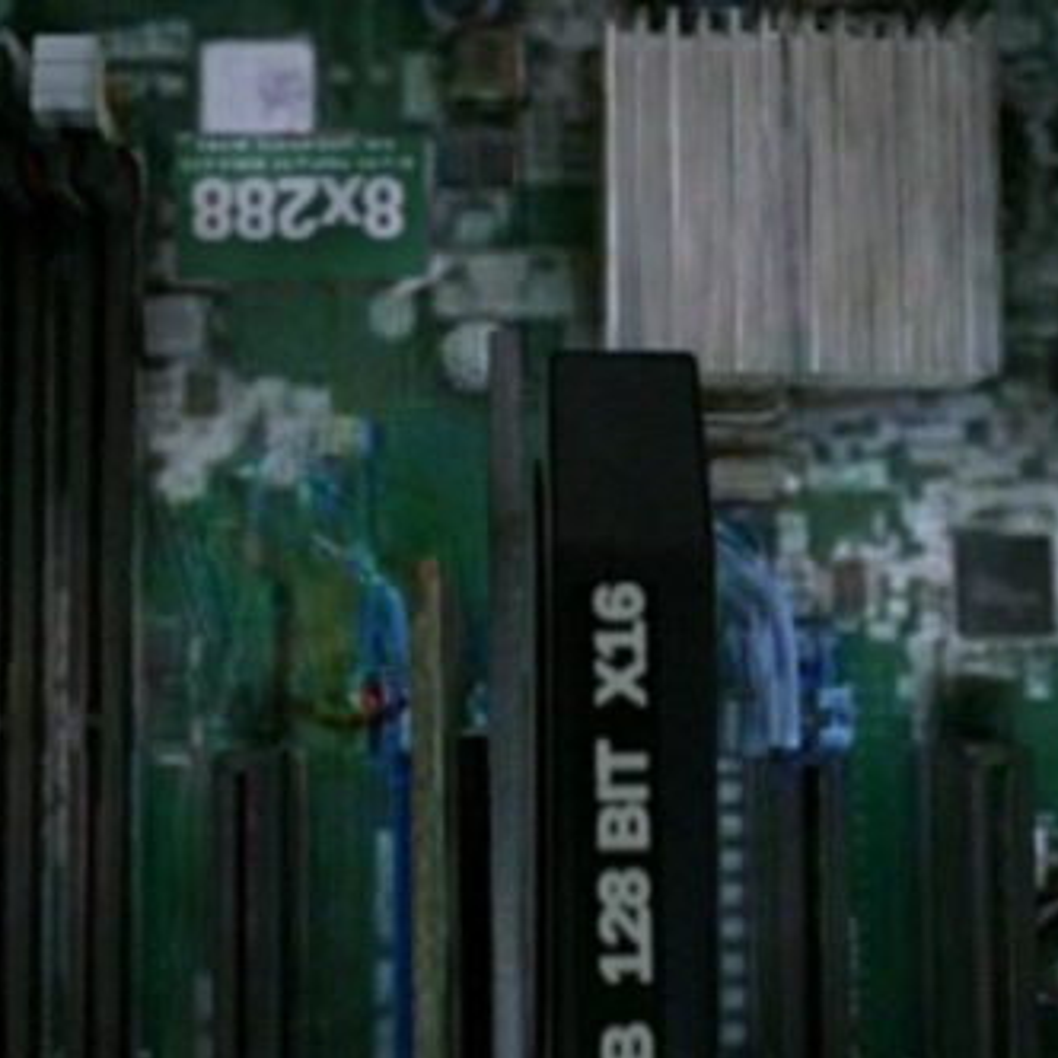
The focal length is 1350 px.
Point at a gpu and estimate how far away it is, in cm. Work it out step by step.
Location: (619, 811)
Opposite edges: (411, 777), (716, 774)
Span in pixels = √((716 − 411)² + (777 − 774)²) = 305 px
True span ≈ 1.5 cm
Depth = focal length × true span ÷ span in pixels = 1350 × 1.5 ÷ 305 = 6.6 cm
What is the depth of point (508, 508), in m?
0.068
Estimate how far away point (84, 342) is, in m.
0.154
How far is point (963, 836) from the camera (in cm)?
14.8
